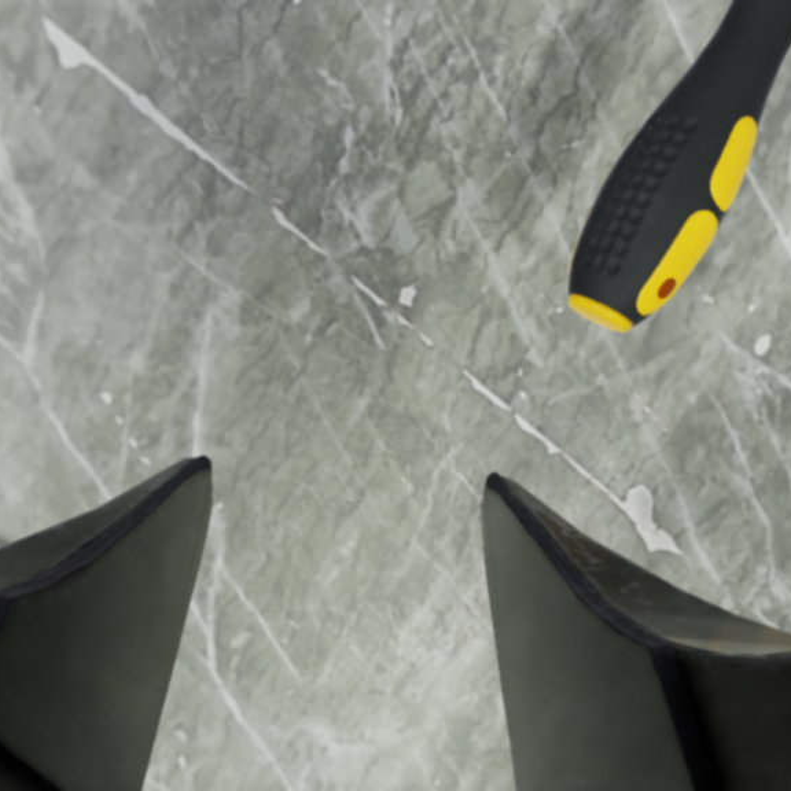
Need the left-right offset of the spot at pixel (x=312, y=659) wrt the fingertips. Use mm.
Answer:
left 20 mm
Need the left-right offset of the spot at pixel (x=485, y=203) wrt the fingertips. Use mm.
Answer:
right 44 mm
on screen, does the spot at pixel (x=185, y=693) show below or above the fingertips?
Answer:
below
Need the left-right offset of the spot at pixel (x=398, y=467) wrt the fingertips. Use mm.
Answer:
right 13 mm
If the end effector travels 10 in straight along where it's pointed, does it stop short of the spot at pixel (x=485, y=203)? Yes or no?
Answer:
no
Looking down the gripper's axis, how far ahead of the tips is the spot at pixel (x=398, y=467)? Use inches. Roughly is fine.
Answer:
3 in
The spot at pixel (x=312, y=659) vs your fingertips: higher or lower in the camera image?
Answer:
lower
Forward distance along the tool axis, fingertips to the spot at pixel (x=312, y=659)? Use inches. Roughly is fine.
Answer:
1 in
